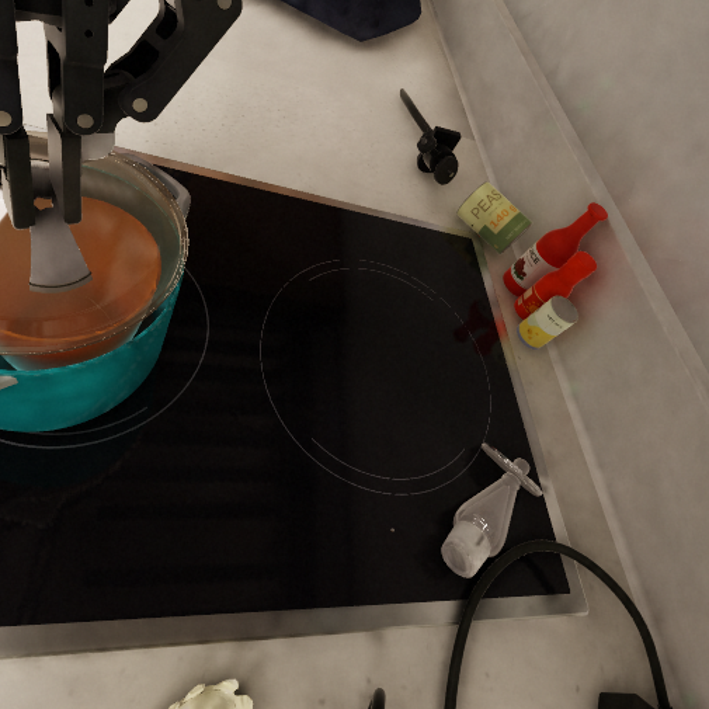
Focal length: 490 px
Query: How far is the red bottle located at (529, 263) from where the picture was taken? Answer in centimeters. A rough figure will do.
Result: About 42 cm.
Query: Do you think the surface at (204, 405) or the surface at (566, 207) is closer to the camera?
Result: The surface at (204, 405).
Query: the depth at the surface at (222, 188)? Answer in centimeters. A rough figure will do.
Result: About 37 cm.
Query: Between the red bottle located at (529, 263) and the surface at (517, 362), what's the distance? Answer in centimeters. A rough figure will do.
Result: About 9 cm.
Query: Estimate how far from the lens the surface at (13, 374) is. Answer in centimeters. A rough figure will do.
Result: About 19 cm.
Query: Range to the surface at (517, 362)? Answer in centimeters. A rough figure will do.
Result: About 41 cm.
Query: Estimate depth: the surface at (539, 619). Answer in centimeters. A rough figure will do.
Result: About 33 cm.
